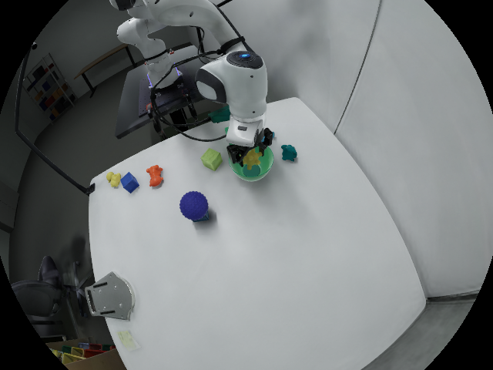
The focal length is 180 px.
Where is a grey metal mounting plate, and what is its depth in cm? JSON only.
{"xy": [121, 301], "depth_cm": 41.5}
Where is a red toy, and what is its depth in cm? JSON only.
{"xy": [155, 183], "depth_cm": 61.4}
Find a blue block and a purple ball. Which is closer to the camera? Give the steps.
Blue block: at (130, 183), depth ≈ 60.1 cm
Purple ball: at (188, 206), depth ≈ 45.7 cm
Depths: 45.7 < 60.1
Answer: purple ball
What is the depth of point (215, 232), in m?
0.552
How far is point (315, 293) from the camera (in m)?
0.444
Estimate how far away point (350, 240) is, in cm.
51.1
